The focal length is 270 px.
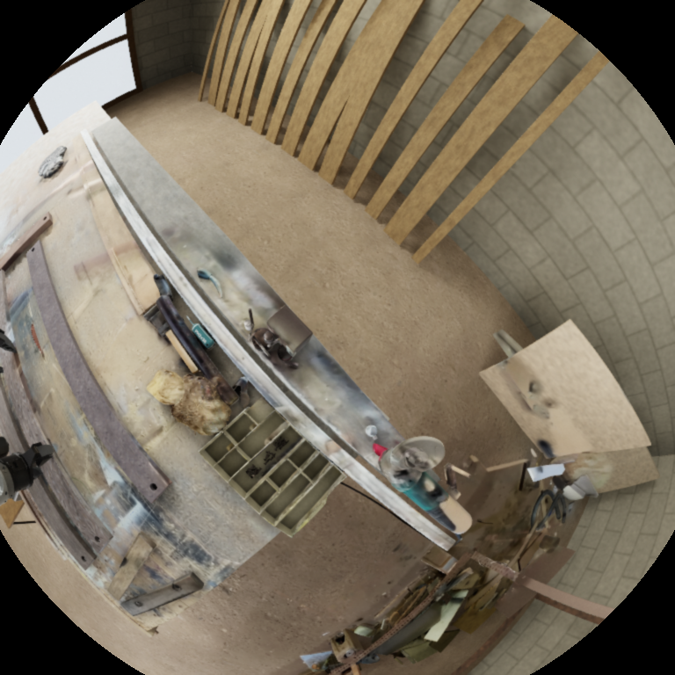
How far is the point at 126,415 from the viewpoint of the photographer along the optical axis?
1.401ft

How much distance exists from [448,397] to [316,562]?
1.152 metres

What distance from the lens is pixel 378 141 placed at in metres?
1.277

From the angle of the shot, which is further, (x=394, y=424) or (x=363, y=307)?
(x=363, y=307)

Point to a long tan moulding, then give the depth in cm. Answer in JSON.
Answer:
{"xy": [143, 290], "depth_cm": 50.0}

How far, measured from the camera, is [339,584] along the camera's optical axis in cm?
97.8

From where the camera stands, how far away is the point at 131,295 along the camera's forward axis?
0.492m

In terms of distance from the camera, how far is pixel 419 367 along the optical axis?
1.436 m

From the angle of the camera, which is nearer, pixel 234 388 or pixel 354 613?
pixel 234 388

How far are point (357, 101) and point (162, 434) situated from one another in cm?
179.0

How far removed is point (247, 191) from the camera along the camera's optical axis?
1518mm

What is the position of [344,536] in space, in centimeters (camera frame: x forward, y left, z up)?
(107.7, -3.7, -99.0)

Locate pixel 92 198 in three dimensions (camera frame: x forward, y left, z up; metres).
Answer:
(0.521, 0.792, 0.451)

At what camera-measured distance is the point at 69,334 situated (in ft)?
1.351

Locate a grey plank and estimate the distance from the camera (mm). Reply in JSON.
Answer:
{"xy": [98, 525], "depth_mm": 290}

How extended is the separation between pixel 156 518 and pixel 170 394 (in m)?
0.287

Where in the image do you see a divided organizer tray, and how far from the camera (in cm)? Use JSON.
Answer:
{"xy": [281, 496], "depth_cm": 46.0}

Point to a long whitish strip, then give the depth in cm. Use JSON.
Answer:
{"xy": [327, 448], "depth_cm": 48.4}

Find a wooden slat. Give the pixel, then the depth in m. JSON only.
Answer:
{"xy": [143, 547], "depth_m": 0.331}

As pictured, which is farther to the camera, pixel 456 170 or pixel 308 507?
pixel 456 170

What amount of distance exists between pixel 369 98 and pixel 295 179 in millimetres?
765

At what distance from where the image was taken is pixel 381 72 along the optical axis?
0.930 m

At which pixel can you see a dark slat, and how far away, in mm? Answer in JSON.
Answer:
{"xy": [192, 584], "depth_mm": 331}
